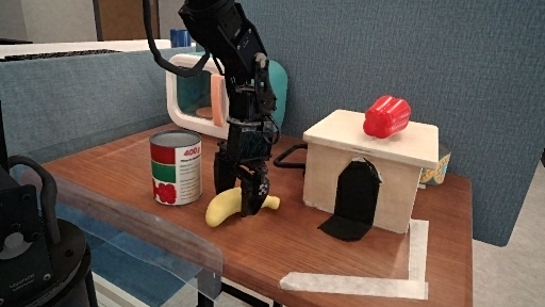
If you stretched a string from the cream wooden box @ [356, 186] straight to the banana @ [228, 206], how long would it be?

6.1 in

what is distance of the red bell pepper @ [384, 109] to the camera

15.7 in

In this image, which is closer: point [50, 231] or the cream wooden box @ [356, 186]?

Point [50, 231]

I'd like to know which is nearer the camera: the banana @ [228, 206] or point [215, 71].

The banana @ [228, 206]

